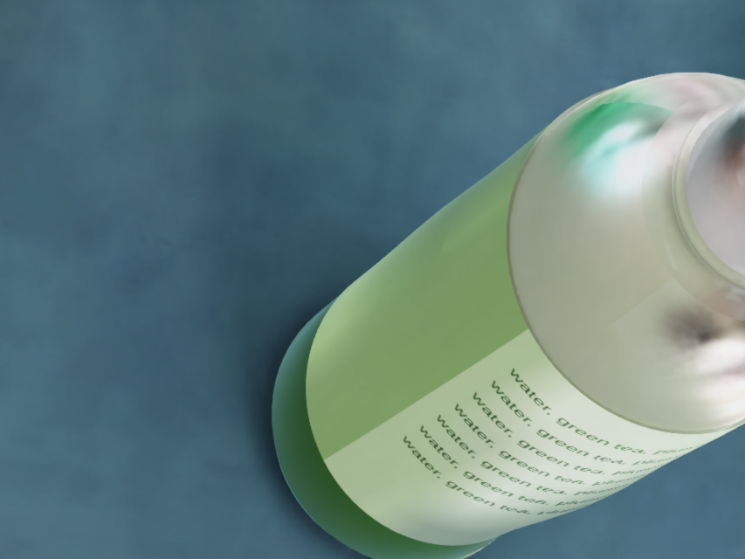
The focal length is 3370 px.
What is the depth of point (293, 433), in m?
0.674
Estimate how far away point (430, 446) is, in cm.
62.0
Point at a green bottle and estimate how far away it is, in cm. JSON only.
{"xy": [592, 281], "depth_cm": 54.6}
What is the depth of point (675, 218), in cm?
53.6
